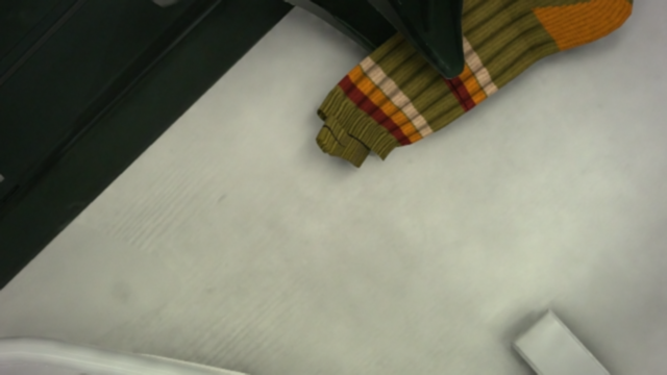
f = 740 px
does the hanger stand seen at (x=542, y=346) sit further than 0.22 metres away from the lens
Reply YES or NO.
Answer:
YES
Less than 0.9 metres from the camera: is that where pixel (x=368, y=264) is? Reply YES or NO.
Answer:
YES
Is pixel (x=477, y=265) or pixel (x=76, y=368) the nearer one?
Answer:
pixel (x=76, y=368)
